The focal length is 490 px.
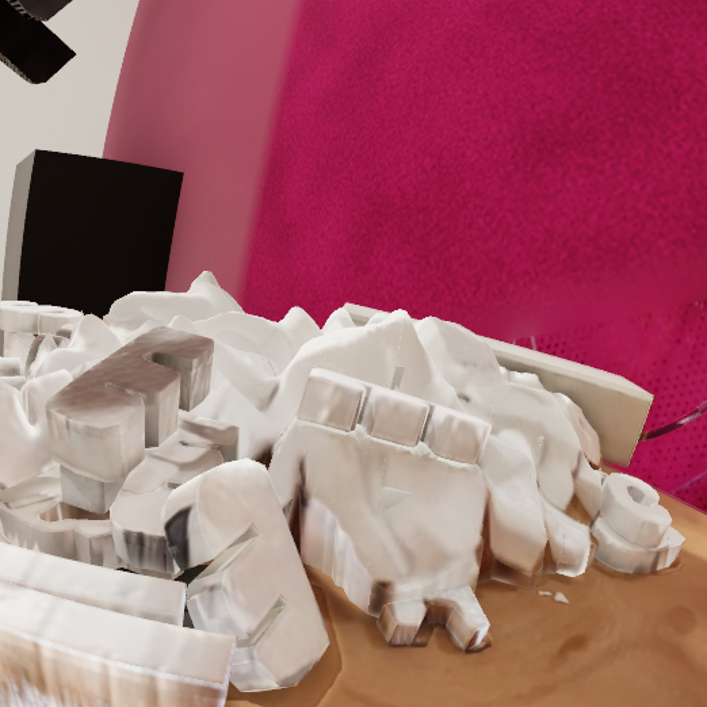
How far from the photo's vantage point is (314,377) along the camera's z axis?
0.502 feet

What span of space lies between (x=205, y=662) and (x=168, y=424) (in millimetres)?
86

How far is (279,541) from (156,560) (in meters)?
0.034

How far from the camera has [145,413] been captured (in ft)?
0.456

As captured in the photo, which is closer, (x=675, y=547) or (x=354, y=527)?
(x=354, y=527)

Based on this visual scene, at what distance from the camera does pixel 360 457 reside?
0.524 ft

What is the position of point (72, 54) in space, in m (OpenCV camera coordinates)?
(-0.141, -0.161, 0.197)

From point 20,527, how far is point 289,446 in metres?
0.091

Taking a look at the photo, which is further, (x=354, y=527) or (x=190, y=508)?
(x=354, y=527)

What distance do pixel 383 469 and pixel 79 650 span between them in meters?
0.110

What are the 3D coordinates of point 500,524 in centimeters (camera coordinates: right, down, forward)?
(5.9, 6.5, 17.9)

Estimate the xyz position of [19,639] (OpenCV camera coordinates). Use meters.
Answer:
(-0.063, 0.055, 0.067)

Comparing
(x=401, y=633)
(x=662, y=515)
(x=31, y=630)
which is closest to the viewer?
(x=31, y=630)

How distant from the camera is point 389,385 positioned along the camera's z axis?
207mm

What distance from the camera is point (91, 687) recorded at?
7.1 centimetres

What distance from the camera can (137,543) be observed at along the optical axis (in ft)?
0.377

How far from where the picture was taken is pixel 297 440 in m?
0.153

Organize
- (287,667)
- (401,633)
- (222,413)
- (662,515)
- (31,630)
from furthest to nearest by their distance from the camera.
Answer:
(662,515), (222,413), (401,633), (287,667), (31,630)

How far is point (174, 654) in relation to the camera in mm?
77

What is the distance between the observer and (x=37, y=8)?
0.111 meters

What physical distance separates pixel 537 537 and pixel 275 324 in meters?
0.160
